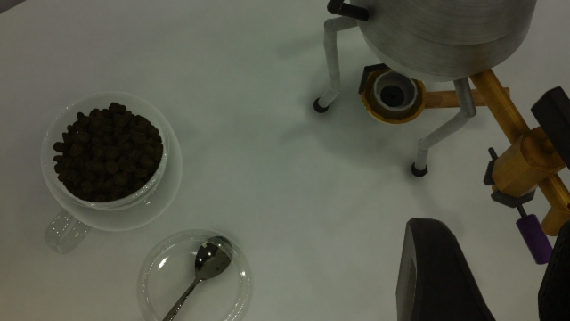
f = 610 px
- jaw tip to the clear coffee cup @ (111, 218) distance: 341 millimetres
- horizontal and vertical gripper correction for point (100, 297): left by 184 millimetres and down by 238 millimetres
- point (215, 81) approach-axis distance ahead of gripper: 407 millimetres
- end effector lateral offset to point (327, 143): left by 5 millimetres
- the silver metal pot @ (469, 35) distance from fingertips: 226 millimetres
